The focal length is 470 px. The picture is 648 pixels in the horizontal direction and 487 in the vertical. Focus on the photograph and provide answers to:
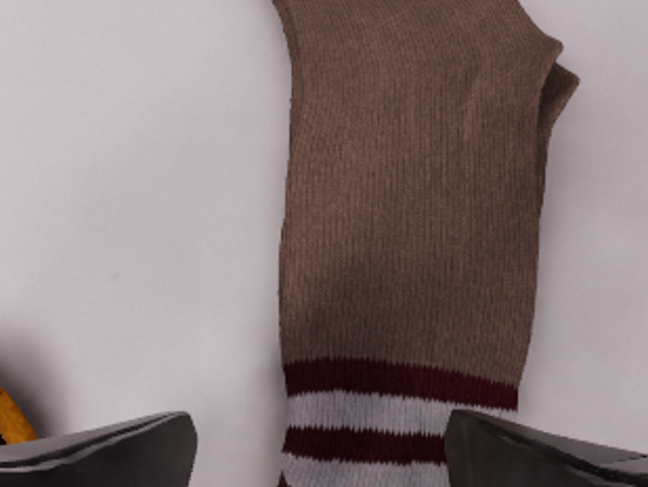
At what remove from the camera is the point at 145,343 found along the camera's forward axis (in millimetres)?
149

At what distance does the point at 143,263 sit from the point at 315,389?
0.07 m

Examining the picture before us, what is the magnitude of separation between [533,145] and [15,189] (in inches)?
7.41

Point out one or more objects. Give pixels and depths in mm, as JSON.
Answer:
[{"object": "grey brown sock", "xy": [437, 217], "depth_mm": 146}]

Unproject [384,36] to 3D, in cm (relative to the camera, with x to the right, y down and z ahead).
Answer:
(2.0, -7.3, 15.6)

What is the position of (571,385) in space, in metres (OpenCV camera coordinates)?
(0.086, 0.046, 0.143)

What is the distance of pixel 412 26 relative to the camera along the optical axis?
0.15 meters

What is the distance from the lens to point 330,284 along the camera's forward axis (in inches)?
5.63

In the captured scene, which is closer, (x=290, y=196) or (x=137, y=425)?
(x=137, y=425)

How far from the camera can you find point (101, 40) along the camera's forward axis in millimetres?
172

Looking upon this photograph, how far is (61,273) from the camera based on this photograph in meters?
0.15

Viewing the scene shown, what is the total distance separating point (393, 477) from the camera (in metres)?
0.12

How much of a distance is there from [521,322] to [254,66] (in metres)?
0.13

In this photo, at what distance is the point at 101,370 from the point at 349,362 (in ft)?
0.28

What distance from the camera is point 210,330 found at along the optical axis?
0.15 metres

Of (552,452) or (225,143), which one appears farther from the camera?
(225,143)

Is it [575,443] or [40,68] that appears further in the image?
[40,68]

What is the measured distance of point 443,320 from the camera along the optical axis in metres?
0.14
